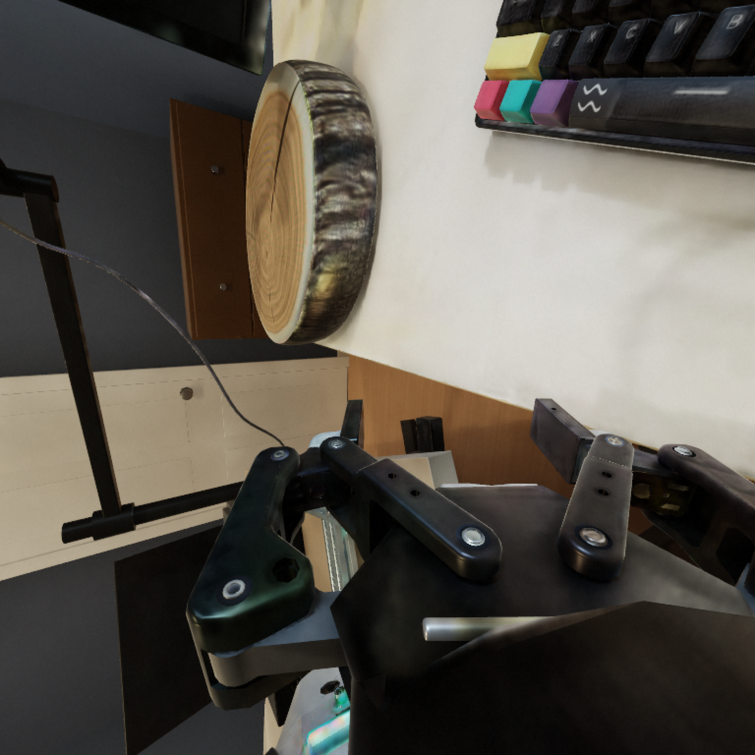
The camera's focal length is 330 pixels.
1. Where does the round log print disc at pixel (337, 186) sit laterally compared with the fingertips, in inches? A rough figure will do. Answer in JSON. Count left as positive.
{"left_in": 3}
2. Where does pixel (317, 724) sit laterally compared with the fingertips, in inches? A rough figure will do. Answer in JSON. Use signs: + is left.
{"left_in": 4}
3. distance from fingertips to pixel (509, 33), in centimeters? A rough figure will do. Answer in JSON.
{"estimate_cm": 22}
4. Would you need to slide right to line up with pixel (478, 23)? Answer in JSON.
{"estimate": true}
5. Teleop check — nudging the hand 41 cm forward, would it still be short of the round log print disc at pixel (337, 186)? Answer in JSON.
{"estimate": false}
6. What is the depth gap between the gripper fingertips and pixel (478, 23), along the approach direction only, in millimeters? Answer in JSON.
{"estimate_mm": 163}
